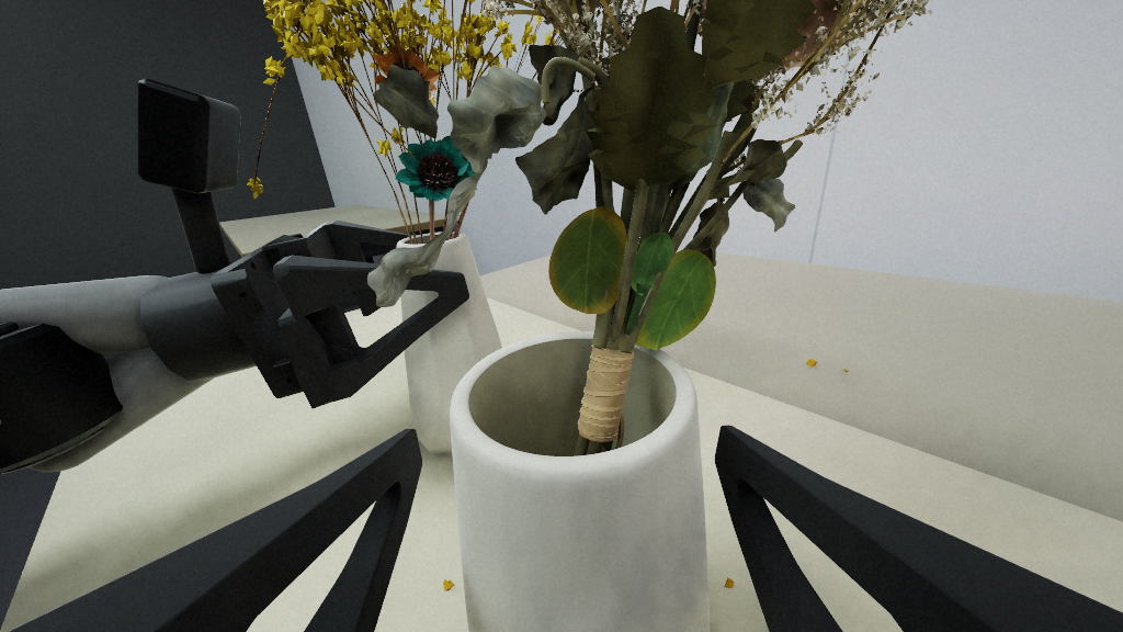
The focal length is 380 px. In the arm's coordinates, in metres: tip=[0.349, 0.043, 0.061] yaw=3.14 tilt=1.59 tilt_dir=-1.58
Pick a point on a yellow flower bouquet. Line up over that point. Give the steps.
Yellow flower bouquet: pixel (319, 45)
Going straight down, the gripper lands at: (583, 627)
Gap right in the picture ≈ -0.090 m
Gap up in the picture ≈ 0.094 m
Picture right, in the arm's axes = (cos(yaw), sin(yaw)) = (cos(3.14), sin(3.14)) = (-1.000, 0.002)
Picture up, in the arm's axes = (-sin(yaw), cos(yaw)) = (-0.002, -1.000)
Move = gap right · picture right + gap up · picture up = -0.090 · (-1.000, 0.002) + 0.094 · (-0.002, -1.000) = (0.090, -0.094) m
Target = tip + move = (0.349, 0.043) + (0.090, -0.094) = (0.439, -0.051) m
Length of the move = √(0.090² + (-0.094)²) = 0.130 m
Lined up before the move (within 0.02 m)? 0.130 ≥ 0.02, so no
